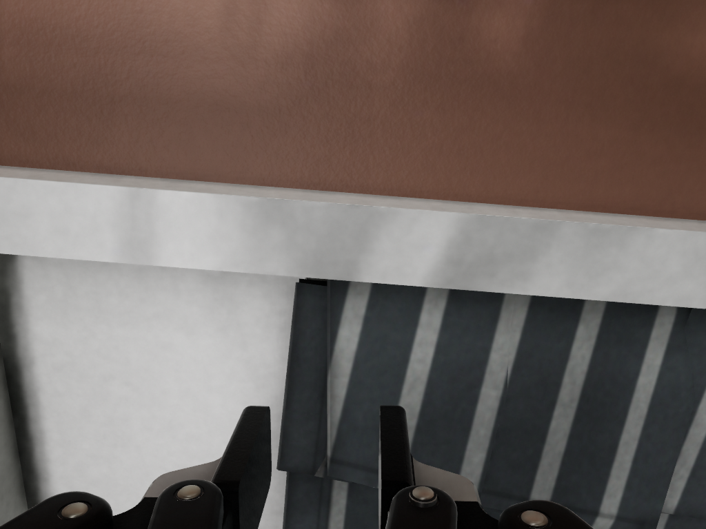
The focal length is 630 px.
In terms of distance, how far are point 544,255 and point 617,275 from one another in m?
0.02

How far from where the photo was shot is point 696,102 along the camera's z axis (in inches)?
8.25

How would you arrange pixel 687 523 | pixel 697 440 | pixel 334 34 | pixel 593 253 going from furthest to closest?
pixel 687 523 → pixel 697 440 → pixel 334 34 → pixel 593 253

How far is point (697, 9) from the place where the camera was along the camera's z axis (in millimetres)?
199

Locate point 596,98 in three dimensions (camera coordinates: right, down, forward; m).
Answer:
(0.081, -0.055, 0.210)

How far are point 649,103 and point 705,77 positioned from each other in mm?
18

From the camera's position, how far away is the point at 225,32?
0.21m

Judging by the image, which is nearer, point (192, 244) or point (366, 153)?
point (192, 244)

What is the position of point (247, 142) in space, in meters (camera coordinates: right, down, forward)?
(-0.036, -0.042, 0.220)

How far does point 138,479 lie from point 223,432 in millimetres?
47

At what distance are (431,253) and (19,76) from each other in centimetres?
15.3

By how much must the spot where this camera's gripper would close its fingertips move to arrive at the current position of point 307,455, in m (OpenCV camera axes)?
(-0.011, 0.030, 0.088)

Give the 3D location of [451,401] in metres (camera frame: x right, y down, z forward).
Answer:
(0.034, 0.047, 0.218)

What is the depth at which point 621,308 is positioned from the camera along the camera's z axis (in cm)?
21.8

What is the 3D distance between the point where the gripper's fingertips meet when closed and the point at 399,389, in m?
0.06

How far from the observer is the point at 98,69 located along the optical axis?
21.2 centimetres

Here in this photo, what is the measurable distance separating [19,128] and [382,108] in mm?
126

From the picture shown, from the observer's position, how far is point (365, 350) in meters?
0.22

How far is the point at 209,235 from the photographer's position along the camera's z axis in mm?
170

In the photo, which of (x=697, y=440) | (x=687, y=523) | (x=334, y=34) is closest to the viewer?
(x=334, y=34)

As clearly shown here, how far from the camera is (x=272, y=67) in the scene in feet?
0.69

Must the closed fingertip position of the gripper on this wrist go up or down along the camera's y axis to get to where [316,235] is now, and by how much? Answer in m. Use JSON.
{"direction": "up", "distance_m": 0.053}

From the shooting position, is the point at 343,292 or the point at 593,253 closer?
the point at 593,253

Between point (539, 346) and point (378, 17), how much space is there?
0.400 ft

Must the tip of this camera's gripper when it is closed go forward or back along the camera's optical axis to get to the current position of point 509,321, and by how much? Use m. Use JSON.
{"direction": "forward", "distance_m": 0.055}

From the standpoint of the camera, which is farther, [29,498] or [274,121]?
[29,498]

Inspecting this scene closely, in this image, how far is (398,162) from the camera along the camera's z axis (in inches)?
8.68
